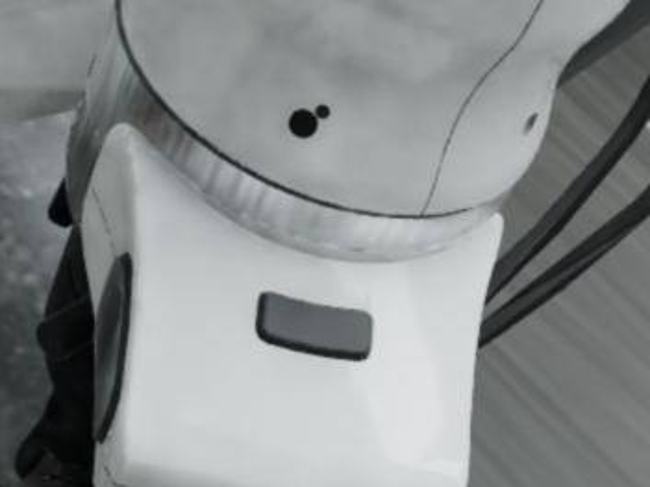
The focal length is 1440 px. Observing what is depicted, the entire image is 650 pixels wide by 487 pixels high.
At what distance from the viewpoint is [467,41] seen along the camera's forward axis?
9.00 inches

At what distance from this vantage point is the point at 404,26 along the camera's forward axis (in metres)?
0.23

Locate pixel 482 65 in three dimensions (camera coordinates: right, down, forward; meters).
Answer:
(0.026, -0.029, 0.236)

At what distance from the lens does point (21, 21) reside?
321mm

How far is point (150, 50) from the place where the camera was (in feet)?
0.84

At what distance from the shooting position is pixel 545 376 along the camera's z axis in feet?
5.32

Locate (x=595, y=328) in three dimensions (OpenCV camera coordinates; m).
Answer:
(0.317, 0.100, 1.671)

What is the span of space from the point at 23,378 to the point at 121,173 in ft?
1.04

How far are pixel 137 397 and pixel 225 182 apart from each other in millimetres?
41

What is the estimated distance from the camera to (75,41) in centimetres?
32.7

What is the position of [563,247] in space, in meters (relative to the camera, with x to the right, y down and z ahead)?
(0.290, 0.005, 1.727)

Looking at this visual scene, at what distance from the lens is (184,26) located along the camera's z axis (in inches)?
9.89

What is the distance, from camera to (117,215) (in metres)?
0.27

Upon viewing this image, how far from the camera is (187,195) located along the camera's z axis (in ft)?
0.85
